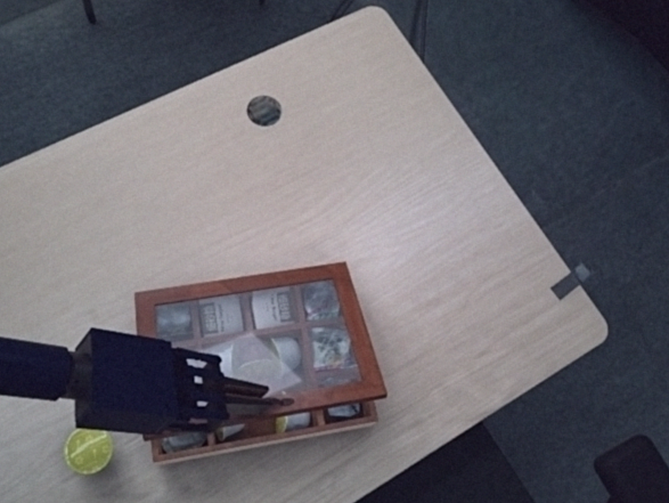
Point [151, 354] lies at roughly 67.9 centimeters from the camera.
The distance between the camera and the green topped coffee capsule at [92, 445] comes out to 81.7 centimeters.
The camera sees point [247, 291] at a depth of 87.0 centimeters.
